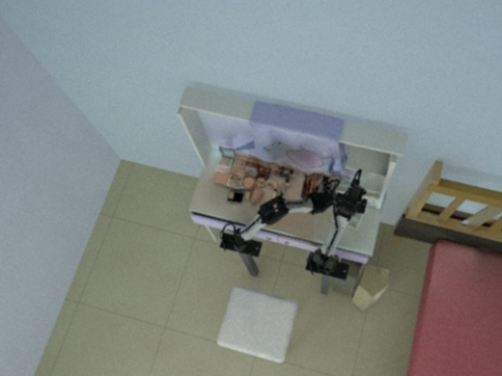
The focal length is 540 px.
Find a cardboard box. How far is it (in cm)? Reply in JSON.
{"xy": [374, 282], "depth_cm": 286.1}
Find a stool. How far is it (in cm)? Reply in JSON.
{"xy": [249, 331], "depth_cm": 291.5}
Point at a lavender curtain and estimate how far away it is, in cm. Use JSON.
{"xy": [284, 126], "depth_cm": 231.0}
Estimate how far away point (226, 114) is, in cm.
235.0
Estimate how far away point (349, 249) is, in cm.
276.1
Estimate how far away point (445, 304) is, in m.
2.927
